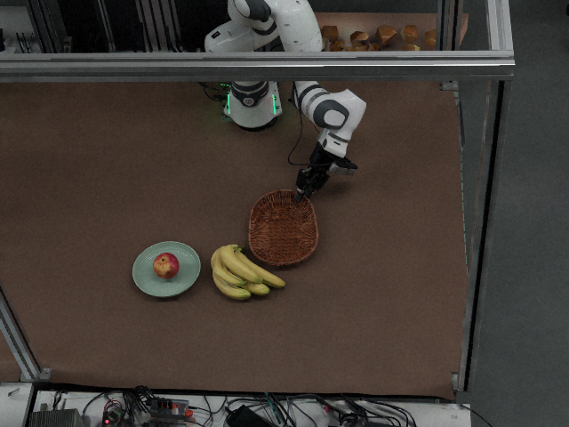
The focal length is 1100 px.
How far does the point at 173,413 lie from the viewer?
289.5 cm

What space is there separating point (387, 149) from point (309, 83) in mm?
397

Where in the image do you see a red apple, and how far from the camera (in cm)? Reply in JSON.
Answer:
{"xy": [163, 261], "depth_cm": 314.6}

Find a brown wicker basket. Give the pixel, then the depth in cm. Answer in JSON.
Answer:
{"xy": [300, 220], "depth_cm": 329.7}

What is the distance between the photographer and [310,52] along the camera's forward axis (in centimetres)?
205.6

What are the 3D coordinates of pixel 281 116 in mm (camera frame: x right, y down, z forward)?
(-10, -317, 3584)

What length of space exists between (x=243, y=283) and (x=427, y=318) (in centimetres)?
52.2

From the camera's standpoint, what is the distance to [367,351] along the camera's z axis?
2.996 m

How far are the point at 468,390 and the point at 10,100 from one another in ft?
6.059

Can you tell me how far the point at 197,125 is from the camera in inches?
141.05

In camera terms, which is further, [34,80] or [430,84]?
[430,84]

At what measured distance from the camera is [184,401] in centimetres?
291.5

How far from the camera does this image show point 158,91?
12.132ft

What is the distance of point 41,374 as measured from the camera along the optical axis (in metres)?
3.010

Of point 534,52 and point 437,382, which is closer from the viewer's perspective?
point 437,382

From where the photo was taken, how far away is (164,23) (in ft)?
14.948

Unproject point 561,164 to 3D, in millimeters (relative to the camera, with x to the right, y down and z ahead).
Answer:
(1095, -195, 4350)

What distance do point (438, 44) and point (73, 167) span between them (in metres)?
1.606

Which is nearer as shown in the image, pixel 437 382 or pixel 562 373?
pixel 437 382
